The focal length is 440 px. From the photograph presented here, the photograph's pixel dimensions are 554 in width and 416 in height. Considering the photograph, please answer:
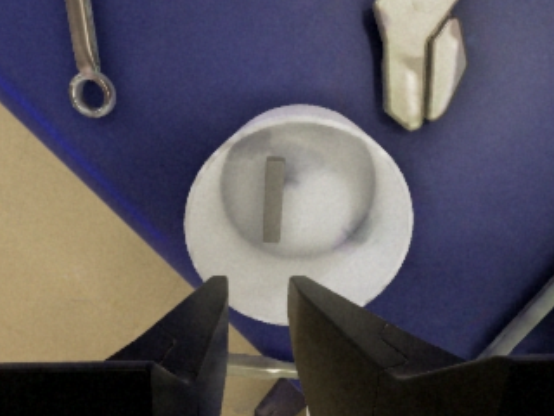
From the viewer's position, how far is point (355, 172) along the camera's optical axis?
0.548ft

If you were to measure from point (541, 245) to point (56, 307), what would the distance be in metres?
1.112

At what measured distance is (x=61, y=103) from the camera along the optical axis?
0.164 m

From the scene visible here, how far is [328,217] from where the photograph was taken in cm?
17.4

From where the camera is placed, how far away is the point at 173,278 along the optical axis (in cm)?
100.2

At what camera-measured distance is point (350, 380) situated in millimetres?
69

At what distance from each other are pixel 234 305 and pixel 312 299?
5.5cm

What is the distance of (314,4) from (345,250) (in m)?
0.088

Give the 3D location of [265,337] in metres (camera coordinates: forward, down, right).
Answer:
(0.200, 0.060, -0.006)

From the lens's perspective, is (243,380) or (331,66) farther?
(243,380)

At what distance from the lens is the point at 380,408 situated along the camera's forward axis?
6.0 cm

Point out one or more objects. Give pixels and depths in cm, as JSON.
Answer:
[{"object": "silver combination spanner", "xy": [85, 51], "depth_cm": 15.2}]

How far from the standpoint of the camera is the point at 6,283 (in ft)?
3.363

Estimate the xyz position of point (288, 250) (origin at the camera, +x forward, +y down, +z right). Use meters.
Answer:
(0.179, 0.018, 0.004)

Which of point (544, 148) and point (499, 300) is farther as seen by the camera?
point (499, 300)

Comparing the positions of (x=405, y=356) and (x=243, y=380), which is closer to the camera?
(x=405, y=356)

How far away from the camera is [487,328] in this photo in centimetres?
19.2

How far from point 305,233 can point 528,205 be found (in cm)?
8.5
